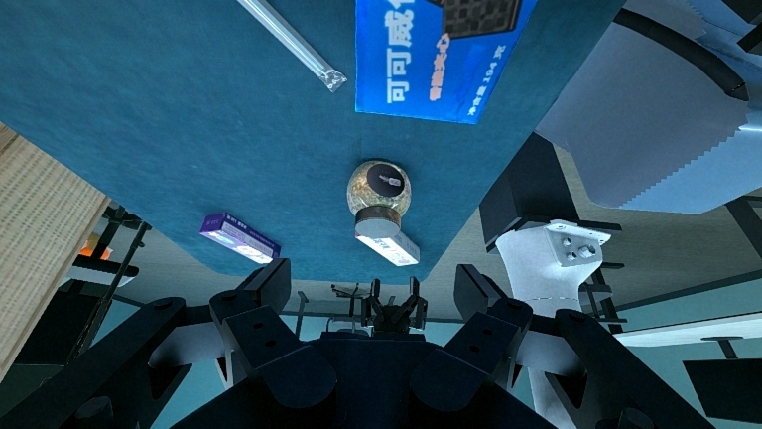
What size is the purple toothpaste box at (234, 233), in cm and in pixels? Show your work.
Actual size ≈ 19.2 cm
Endpoints: (204, 218), (279, 256)
Size in pixels = √((279 − 204)² + (256 − 218)²) = 84 px
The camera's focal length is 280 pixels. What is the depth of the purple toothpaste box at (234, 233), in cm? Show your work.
Depth = focal length × actual size ÷ size in pixels = 280 × 19.2 ÷ 84 = 64.0 cm
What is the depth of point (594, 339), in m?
0.083
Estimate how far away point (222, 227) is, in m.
0.558
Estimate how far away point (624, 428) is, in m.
0.058
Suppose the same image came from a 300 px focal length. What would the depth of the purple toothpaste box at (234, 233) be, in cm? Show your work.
Depth = focal length × actual size ÷ size in pixels = 300 × 19.2 ÷ 84 = 68.6 cm
